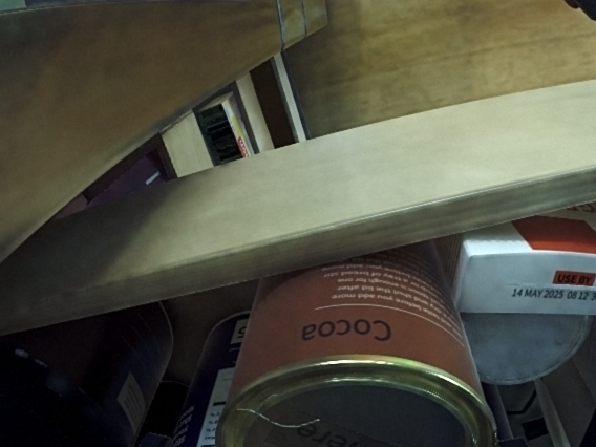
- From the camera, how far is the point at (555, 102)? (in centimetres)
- 17.7 cm.
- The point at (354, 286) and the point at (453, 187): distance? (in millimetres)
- 41 mm.
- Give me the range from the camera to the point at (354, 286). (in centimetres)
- 12.6 cm.
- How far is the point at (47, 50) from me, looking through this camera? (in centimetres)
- 11.0 cm.
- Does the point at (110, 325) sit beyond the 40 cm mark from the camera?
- No.
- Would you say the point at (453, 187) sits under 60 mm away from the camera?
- No.
